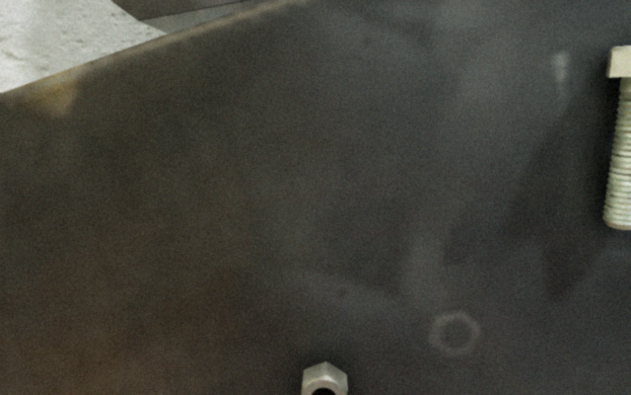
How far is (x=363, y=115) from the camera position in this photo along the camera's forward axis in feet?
0.329

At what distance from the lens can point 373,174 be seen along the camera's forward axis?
104mm

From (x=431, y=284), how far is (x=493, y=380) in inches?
1.43

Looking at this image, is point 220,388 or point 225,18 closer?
point 225,18

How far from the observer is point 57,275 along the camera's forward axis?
113 millimetres

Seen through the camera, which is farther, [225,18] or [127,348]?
[127,348]

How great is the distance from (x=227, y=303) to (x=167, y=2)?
0.857 m

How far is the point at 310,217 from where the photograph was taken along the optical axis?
107mm

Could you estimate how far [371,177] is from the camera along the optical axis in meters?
0.104

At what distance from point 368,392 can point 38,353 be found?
100mm

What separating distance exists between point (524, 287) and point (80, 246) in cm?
12.5

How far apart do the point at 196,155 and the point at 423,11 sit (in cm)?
6.7

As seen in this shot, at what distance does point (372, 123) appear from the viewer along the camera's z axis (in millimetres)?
101

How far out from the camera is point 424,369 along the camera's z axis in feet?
0.382

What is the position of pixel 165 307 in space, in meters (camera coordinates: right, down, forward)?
(-0.044, 0.032, 0.114)

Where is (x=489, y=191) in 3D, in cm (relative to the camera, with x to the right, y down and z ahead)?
(4.6, -0.2, 10.4)

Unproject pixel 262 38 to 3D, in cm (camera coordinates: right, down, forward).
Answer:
(-1.3, -3.9, 9.7)

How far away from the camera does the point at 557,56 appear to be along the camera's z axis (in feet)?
0.314

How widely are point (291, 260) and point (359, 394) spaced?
47 millimetres

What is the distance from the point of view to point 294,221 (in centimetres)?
10.7
